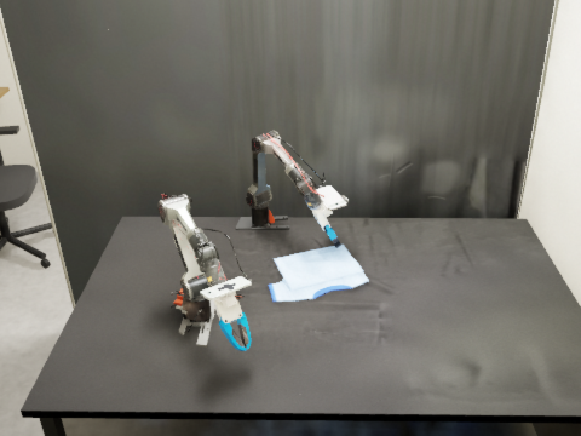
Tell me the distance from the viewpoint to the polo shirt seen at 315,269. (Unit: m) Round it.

approximately 2.5 metres

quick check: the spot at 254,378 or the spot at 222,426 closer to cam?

the spot at 254,378

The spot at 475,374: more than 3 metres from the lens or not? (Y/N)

N

